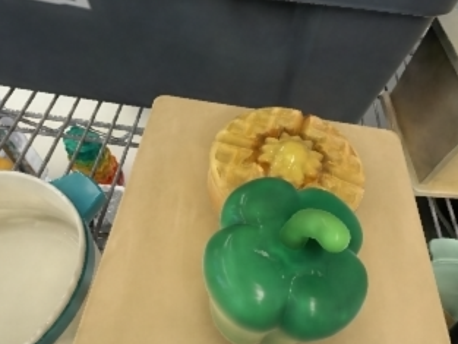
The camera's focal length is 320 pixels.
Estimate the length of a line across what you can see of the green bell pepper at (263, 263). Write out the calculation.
True size: about 4.2 cm
Edges: (203, 271), (358, 252)
Size in the image = sqrt((358 - 203)^2 + (271 - 252)^2) = 156 px
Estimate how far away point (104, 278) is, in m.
0.126
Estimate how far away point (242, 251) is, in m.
0.080
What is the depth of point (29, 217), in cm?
23.5
